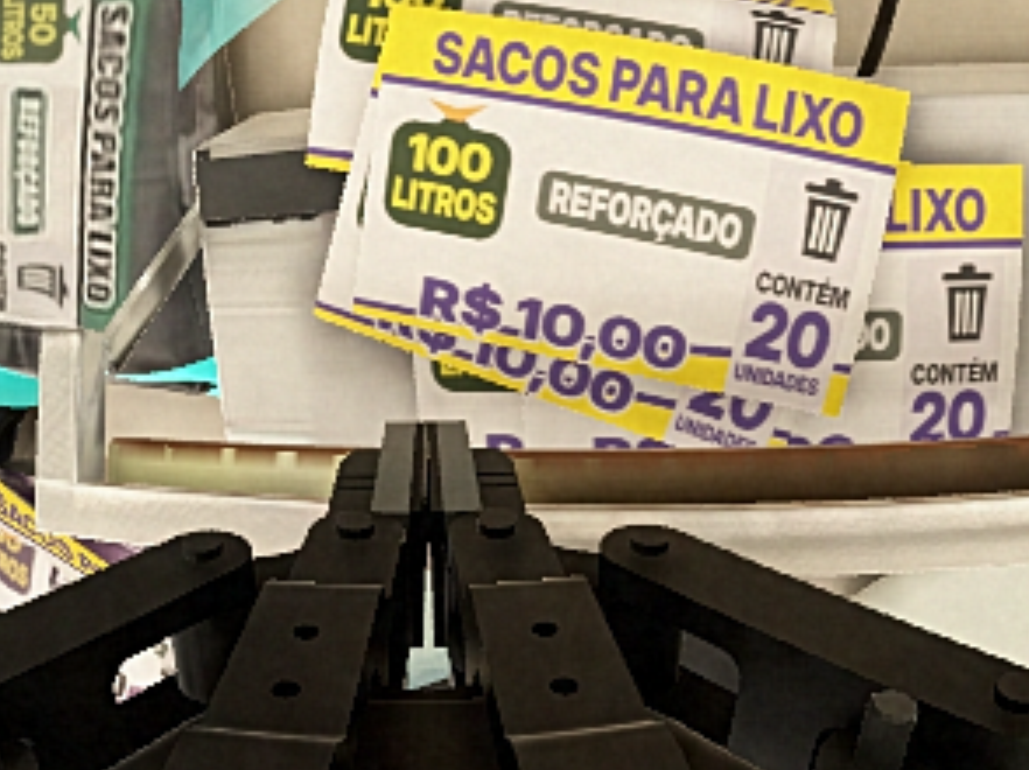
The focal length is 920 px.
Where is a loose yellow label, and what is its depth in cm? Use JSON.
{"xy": [530, 166], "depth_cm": 25.2}
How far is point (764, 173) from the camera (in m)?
0.234
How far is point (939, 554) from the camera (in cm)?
17.3
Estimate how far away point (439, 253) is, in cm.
26.4
